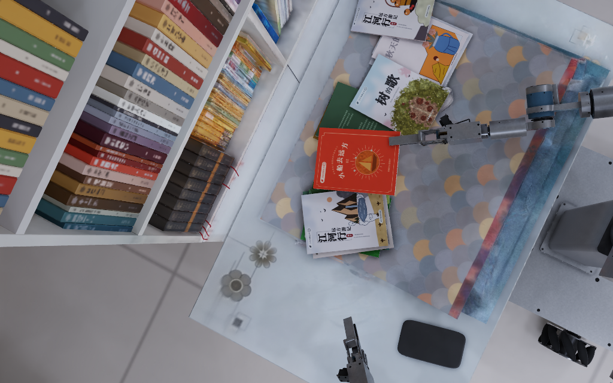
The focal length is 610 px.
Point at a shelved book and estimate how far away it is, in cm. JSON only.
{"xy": [185, 155], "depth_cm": 134.7}
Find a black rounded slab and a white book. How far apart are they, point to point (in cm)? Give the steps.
Black rounded slab: at (430, 343), depth ~ 161.9 cm
White book: at (360, 213), depth ~ 165.3 cm
Offset in the image plane ~ 38.8 cm
Depth offset = 165.3 - 161.9 = 3.4 cm
Straight-line distance = sqrt(offset in the image plane**2 + depth offset**2) = sqrt(38.8**2 + 3.4**2) = 38.9 cm
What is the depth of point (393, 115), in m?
1.673
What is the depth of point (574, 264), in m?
1.935
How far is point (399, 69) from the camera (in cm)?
167.4
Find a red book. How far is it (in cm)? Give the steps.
Location: (356, 158)
Opposite edges: (316, 156), (398, 163)
Apparent span = sqrt((398 - 316)**2 + (163 - 156)**2) = 82 px
Physical span ~ 21.9 cm
Distance = focal length * physical span / apparent span = 610 * 21.9 / 82 = 162.9 cm
